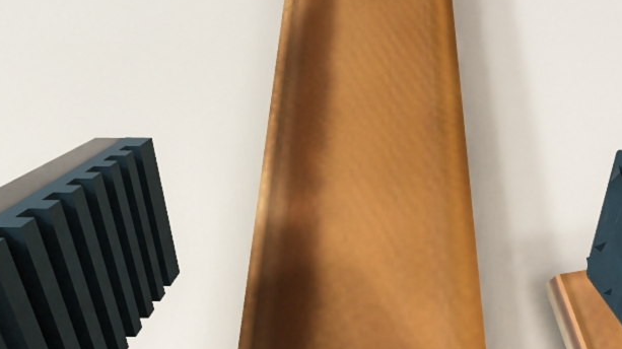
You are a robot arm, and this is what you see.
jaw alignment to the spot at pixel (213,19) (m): left by 0.057 and up by 0.021
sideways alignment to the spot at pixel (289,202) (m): left by 0.019
